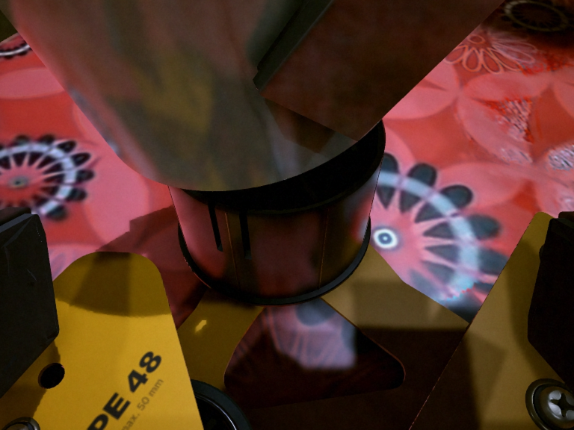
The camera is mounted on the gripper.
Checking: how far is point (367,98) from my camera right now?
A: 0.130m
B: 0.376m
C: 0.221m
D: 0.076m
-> D
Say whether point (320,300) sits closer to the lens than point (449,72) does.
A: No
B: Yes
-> B
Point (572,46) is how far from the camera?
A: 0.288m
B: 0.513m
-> A
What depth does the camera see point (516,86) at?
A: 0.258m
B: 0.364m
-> A
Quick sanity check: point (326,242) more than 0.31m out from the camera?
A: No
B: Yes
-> A
